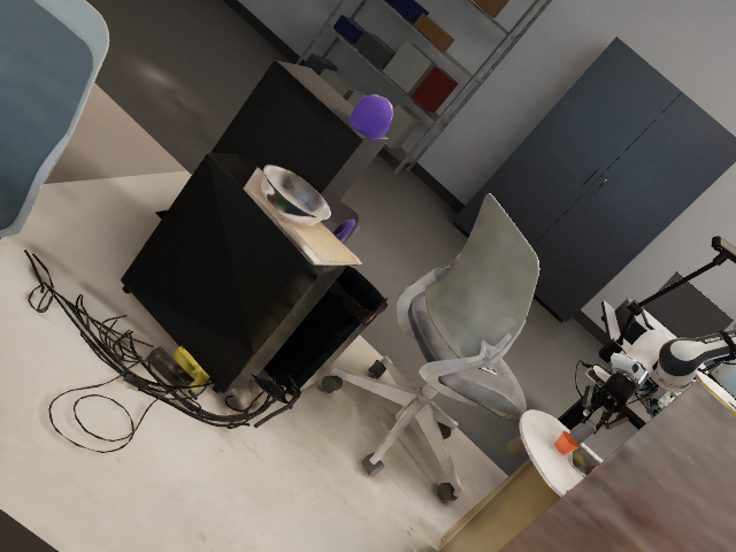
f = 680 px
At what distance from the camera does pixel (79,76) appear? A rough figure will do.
About 109 centimeters

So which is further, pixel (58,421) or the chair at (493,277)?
The chair at (493,277)

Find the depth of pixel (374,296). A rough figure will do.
About 227 centimeters

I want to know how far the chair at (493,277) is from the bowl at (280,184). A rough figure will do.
About 71 centimeters

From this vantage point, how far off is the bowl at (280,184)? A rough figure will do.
About 202 centimeters

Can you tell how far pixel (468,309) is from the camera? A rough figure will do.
About 216 centimeters

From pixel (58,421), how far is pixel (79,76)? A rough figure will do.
About 85 centimeters

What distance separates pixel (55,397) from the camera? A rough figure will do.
About 162 centimeters

